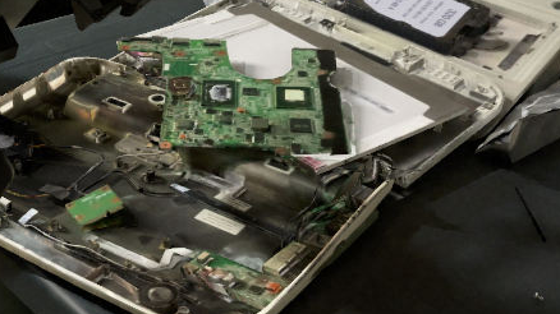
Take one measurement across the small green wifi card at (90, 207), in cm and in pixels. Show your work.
Real size ≈ 3.1 cm
Edges: (72, 217), (116, 195)
Apparent size = √((116 - 72)² + (217 - 195)²) = 49 px
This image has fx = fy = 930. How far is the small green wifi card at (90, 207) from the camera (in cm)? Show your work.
Distance = focal length × real size / apparent size = 930 × 3.1 / 49 = 58.8 cm
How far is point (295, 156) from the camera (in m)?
0.611
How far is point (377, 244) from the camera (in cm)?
58.4
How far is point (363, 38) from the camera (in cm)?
77.6
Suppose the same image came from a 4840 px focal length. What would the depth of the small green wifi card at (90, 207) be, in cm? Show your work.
Distance = focal length × real size / apparent size = 4840 × 3.1 / 49 = 306.2 cm
